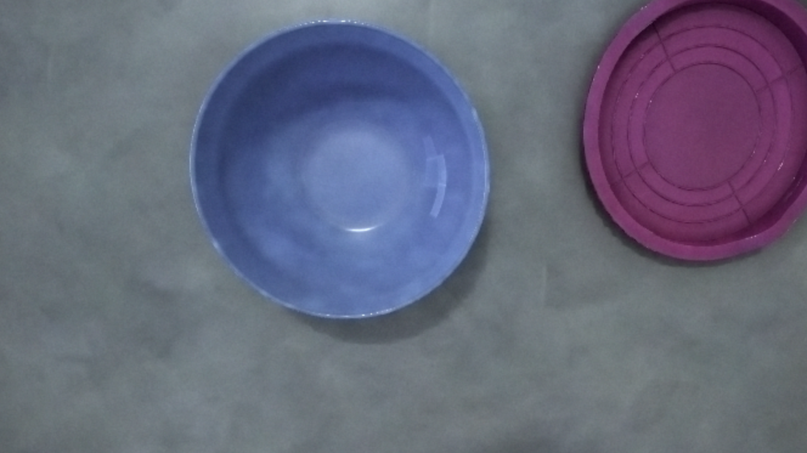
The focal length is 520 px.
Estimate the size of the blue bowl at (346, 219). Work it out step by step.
Physical size ≈ 15.2 cm
Edge pixels: (339, 19), (339, 319)
Size in pixels = 319 - 19 = 300 px
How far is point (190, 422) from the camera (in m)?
0.35
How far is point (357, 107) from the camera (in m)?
0.32
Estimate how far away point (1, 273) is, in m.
0.32
